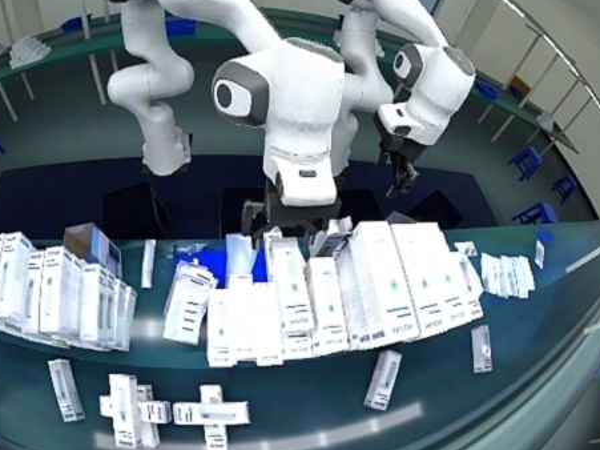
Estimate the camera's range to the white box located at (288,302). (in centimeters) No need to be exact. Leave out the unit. 43
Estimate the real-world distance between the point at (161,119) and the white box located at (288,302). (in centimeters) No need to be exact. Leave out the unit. 63
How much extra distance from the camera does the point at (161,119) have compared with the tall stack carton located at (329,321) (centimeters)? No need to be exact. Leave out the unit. 23
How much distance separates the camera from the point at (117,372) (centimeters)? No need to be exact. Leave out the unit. 51
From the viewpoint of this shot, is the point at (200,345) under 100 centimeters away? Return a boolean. true
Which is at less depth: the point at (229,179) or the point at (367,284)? point at (367,284)
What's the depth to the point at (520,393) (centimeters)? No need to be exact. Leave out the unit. 66
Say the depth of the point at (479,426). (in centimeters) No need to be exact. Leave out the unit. 59
